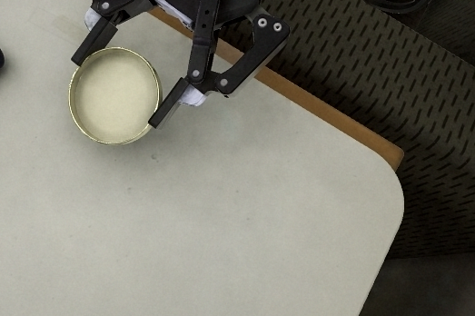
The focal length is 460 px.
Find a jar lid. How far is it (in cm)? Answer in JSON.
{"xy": [102, 87], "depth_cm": 32.5}
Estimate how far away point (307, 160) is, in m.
0.38
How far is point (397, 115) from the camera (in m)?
0.46
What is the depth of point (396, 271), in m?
0.77
